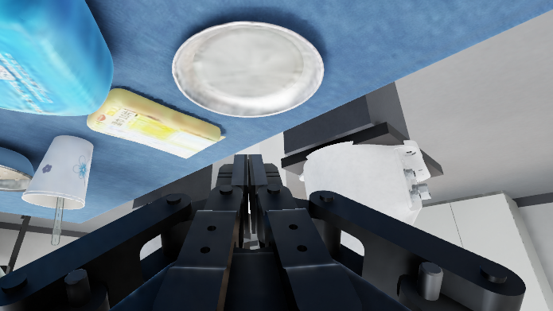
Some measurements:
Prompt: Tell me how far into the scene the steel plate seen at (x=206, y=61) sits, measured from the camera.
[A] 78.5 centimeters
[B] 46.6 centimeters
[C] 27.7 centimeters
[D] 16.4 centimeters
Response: [C]

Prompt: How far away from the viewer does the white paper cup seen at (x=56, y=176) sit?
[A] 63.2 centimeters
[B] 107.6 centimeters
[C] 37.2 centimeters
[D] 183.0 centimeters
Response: [C]

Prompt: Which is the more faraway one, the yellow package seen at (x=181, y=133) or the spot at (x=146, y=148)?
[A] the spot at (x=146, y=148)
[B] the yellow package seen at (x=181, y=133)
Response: [A]

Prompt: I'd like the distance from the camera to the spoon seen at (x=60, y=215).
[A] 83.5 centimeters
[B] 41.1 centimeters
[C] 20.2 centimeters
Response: [B]

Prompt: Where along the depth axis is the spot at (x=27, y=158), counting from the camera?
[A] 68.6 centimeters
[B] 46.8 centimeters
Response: [B]

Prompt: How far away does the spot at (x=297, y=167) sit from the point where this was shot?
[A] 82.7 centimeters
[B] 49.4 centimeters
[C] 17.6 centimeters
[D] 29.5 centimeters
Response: [B]

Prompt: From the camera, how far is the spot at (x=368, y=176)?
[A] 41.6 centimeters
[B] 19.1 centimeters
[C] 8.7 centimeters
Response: [A]

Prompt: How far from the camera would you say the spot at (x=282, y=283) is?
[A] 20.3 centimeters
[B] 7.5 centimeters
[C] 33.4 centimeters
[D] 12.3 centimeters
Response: [B]

